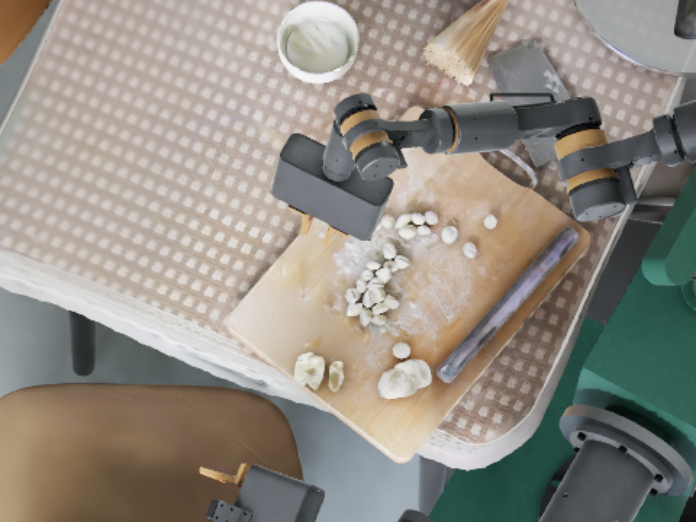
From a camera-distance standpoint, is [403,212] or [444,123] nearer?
[444,123]

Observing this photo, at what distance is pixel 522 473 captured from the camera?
499.7 cm

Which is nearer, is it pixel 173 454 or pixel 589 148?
pixel 589 148

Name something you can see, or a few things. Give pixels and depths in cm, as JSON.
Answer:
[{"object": "white bowl", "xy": [334, 39], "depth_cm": 467.1}, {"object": "dark rolling pin", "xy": [564, 239], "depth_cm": 455.1}, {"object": "straw brush", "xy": [457, 48], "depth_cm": 462.3}, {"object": "dumpling", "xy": [309, 371], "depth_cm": 449.2}]

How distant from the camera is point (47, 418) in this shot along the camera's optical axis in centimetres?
480.6

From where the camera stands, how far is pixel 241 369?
4.536 m

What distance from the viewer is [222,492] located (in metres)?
4.775

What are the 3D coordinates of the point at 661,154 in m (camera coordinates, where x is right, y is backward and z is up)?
(0.386, -4.338, 0.131)

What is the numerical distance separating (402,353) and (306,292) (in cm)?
15.0

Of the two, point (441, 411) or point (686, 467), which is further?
point (441, 411)

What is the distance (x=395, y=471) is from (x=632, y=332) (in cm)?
127.1

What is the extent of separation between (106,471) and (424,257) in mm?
557

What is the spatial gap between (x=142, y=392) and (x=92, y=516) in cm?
19.2

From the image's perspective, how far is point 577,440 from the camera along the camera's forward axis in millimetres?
4080

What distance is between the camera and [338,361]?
4.498 meters

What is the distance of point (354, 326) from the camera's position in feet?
14.860

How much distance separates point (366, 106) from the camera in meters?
4.234

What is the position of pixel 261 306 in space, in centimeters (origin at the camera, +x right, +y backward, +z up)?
(-11.1, -453.6, -5.9)
